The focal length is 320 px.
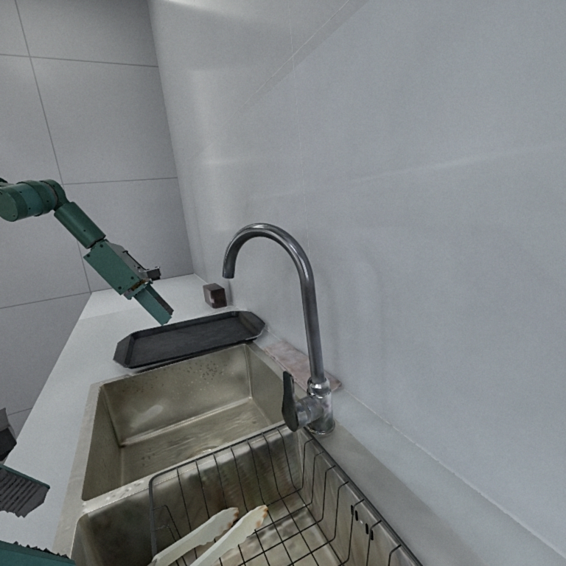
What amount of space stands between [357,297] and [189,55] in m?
1.182

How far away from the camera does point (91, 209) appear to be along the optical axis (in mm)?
1766

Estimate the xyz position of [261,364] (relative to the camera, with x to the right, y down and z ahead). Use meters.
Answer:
(-0.054, 0.210, 0.816)

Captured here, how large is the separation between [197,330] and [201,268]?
2.663ft

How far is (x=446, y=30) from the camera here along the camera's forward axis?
32.6 cm

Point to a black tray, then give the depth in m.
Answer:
[220, 324], 1.088 m

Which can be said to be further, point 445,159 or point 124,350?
point 124,350

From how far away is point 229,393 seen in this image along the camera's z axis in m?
0.919

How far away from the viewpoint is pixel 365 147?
0.461 m

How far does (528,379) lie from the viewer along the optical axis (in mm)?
321

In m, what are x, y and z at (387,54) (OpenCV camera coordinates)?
(0.131, -0.286, 0.397)

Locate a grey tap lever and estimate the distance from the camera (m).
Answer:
(294, 410), 0.485 m

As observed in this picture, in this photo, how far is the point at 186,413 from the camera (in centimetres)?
87.0

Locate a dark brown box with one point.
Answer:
(214,300)

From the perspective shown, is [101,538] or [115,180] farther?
[115,180]

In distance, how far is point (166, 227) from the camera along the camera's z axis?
1.952m

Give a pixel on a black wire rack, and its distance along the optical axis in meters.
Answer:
(382, 517), 0.376 meters

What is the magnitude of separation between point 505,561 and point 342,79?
2.062 ft

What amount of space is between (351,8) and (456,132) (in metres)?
0.255

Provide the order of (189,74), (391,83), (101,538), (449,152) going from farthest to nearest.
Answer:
(189,74) > (101,538) > (391,83) > (449,152)

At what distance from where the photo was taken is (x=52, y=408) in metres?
0.690
